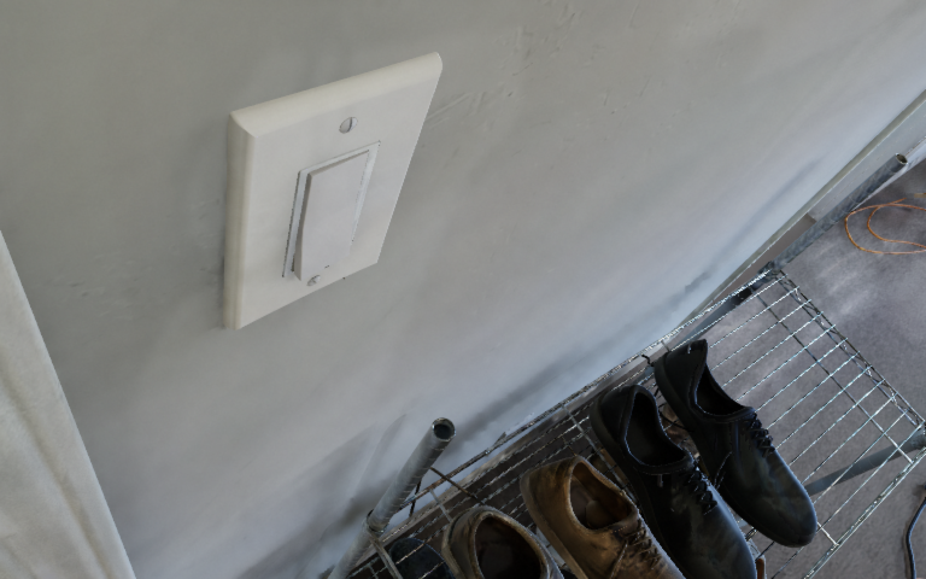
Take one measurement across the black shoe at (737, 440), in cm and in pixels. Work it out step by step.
Actual size ~ 10.5 cm
Edge pixels: (704, 464), (761, 424)
Size in pixels = sqrt((761 - 704)**2 + (464 - 424)**2) = 70 px
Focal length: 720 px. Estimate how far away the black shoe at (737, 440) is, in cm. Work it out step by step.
Depth = focal length * actual size / size in pixels = 720 * 10.5 / 70 = 108.0 cm
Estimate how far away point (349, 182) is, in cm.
26.9
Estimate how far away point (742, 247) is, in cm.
136.4
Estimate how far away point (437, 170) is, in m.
0.326
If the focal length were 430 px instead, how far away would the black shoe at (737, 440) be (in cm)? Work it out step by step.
Depth = focal length * actual size / size in pixels = 430 * 10.5 / 70 = 64.5 cm
